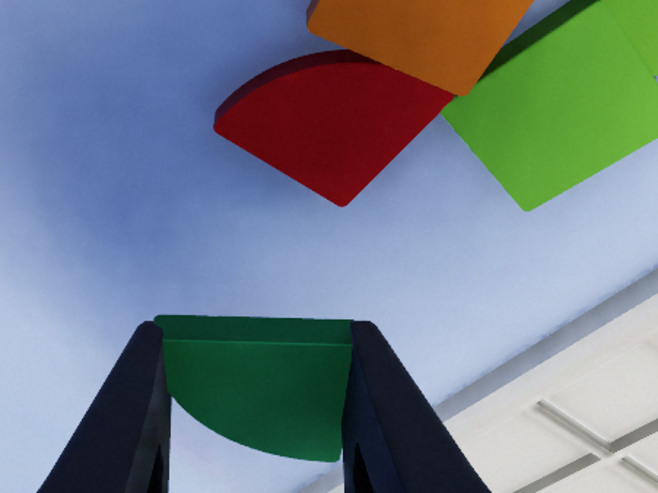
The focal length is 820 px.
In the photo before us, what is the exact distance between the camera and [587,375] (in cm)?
16.8

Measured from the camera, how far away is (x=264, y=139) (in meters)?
0.12

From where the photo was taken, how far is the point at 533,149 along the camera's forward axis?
0.13 metres

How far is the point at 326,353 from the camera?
10.0 cm

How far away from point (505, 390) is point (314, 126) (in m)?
0.07

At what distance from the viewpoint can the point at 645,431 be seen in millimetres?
179

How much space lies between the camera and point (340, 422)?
0.11m

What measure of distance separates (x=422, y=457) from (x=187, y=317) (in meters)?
0.04

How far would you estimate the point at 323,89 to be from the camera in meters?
0.12

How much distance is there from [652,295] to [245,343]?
8.5cm

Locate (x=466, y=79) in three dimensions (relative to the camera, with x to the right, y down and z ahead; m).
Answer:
(0.019, -0.024, 0.120)

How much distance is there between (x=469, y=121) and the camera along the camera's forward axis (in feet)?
0.41

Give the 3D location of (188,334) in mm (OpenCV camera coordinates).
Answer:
(-17, 11, 97)

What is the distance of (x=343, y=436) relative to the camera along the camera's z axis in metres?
0.11

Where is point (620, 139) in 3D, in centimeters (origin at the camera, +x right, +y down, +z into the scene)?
(4.3, -1.6, 12.9)
